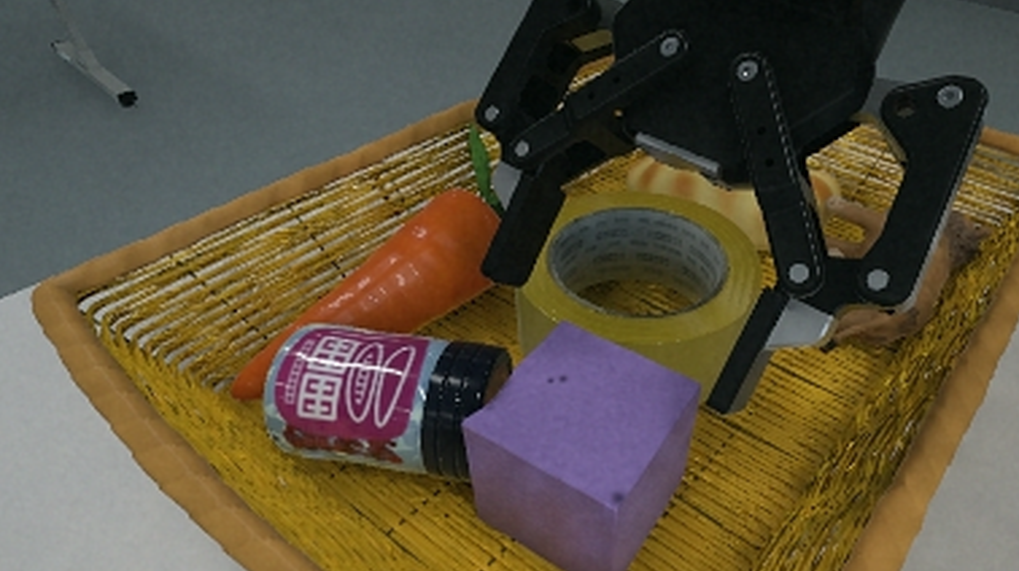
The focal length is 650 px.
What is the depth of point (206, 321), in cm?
28.0
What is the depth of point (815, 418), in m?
0.29
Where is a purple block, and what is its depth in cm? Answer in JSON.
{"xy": [540, 448], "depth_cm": 20.1}
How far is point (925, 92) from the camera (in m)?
0.16
